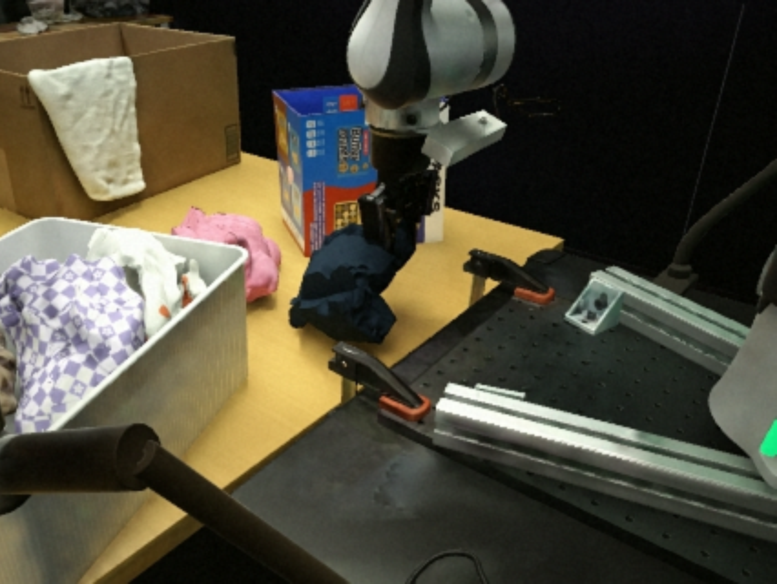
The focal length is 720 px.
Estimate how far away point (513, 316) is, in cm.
78.3
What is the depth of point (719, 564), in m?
0.49
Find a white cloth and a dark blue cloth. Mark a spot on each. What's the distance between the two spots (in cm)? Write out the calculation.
White cloth: at (92, 99), depth ≈ 119.7 cm
Dark blue cloth: at (336, 291), depth ≈ 86.2 cm
Difference in the image plane ≈ 50.7 cm
Depth difference = 119.7 - 86.2 = 33.5 cm
Total distance = √(difference in the image plane² + depth difference²) = √(50.7² + 33.5²) = 60.8 cm
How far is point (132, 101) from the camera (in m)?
1.27
